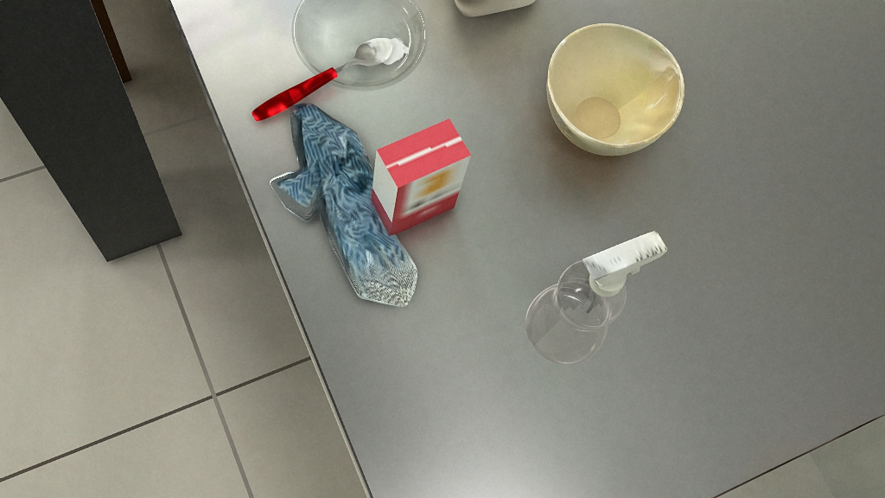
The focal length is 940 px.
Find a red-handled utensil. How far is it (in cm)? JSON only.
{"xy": [267, 110], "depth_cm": 96.9}
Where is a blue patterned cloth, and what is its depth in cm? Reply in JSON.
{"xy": [357, 245], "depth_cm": 91.9}
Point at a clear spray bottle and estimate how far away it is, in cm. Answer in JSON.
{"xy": [567, 331], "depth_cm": 86.4}
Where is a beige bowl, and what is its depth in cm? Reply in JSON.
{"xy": [620, 105], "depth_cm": 102.4}
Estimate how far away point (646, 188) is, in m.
0.999
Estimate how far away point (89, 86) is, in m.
1.194
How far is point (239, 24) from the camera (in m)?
1.012
